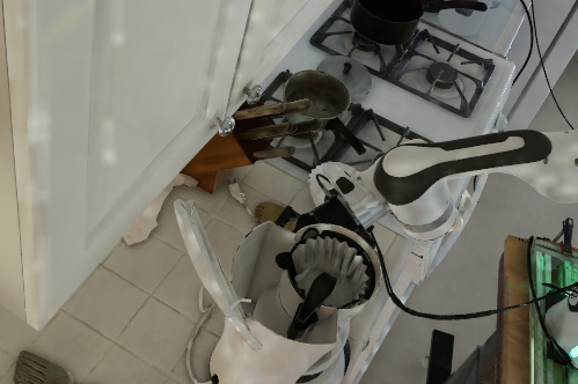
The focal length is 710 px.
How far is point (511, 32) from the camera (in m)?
2.072
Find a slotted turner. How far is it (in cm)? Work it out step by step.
Location: (52, 381)
Edges: (15, 368), (64, 368)
Size in pixels = 64 - 15 = 49 px
Real size ~ 8.0 cm
Depth = focal length * real size / size in pixels = 710 * 8.0 / 49 = 115.9 cm
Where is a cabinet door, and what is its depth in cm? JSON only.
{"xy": [104, 91], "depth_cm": 59.4}
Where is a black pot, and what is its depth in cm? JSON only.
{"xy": [381, 24], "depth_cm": 185.1}
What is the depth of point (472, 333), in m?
2.466
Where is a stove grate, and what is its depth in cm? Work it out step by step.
Location: (400, 66)
Edges: (404, 53), (484, 91)
Size in pixels = sqrt((484 - 404)**2 + (91 - 53)**2) = 89 px
Real size ~ 23.1 cm
Depth = focal length * real size / size in pixels = 710 * 23.1 / 89 = 184.3 cm
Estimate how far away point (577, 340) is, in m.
1.525
